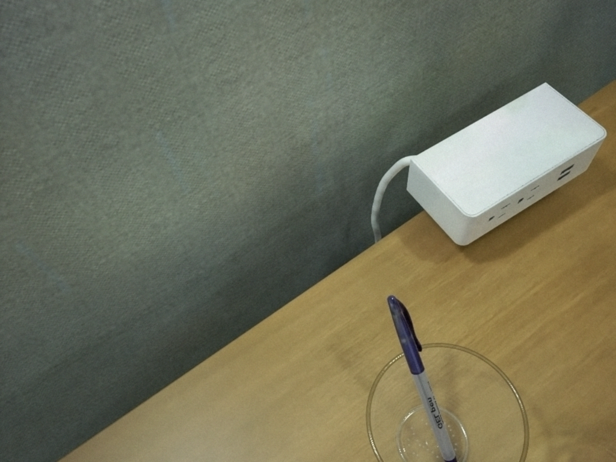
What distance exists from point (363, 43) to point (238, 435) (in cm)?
32.1

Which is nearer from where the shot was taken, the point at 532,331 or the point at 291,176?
the point at 532,331

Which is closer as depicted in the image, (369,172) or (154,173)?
(154,173)

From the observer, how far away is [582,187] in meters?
0.492

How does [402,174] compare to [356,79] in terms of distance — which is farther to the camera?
[402,174]

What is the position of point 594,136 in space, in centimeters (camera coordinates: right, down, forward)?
(22.2, -7.3, 41.8)

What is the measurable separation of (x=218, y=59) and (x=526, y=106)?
0.822 ft

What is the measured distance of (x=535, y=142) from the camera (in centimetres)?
42.0

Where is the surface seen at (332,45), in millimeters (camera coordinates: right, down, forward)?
(19, -143, 418)

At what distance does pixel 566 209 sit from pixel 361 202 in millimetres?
210

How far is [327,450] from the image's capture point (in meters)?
0.394

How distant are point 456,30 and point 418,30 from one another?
5.3 centimetres

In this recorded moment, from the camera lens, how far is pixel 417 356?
0.338m

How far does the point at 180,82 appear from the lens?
35.9cm

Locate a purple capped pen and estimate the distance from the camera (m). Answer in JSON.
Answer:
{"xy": [397, 312], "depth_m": 0.328}

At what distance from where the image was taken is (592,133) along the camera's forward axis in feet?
1.377

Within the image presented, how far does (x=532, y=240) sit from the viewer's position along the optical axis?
0.468 m

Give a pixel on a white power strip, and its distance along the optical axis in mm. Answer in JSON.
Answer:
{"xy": [456, 189], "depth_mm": 404}

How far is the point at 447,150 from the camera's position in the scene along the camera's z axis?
0.423 meters
